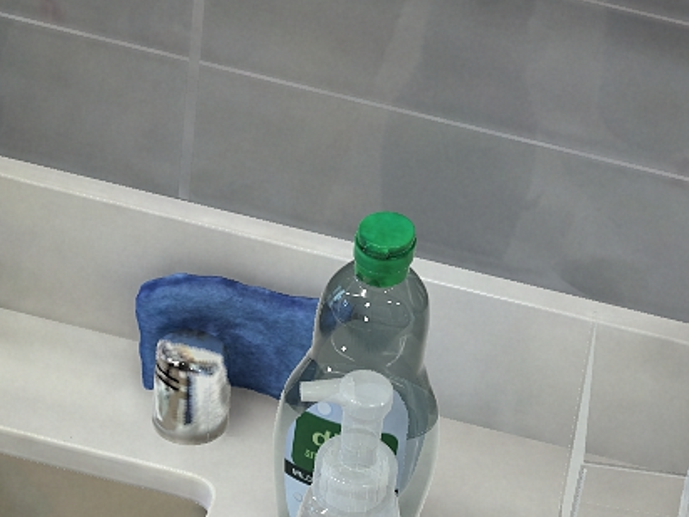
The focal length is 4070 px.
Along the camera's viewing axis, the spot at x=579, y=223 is 2.17 meters out.
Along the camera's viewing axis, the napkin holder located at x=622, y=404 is 2.17 meters out.
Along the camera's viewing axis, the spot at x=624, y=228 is 2.16 meters out.
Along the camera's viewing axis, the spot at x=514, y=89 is 2.12 meters out.
